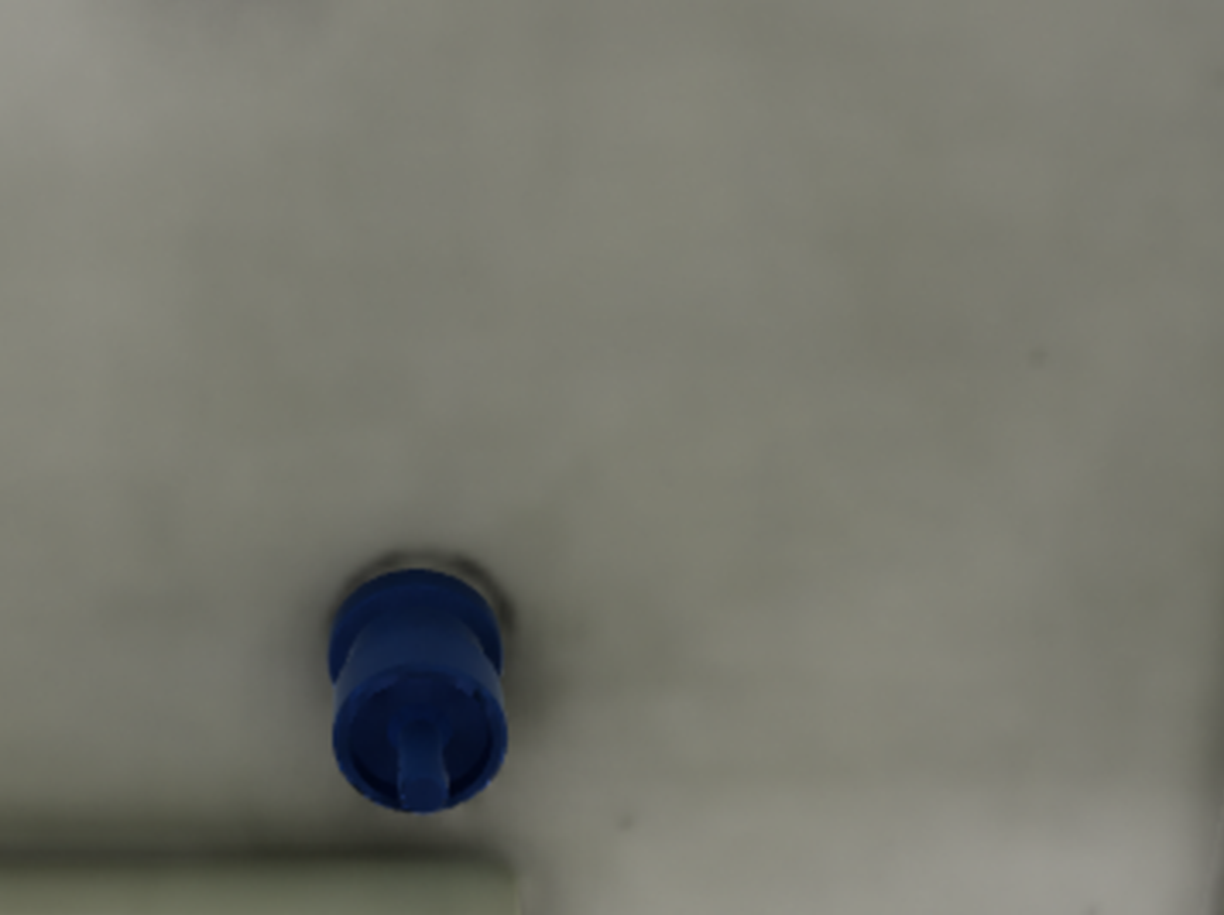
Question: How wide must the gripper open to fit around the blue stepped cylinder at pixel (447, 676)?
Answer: 0.013 metres

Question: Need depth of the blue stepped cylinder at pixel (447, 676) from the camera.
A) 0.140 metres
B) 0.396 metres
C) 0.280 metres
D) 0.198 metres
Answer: A)

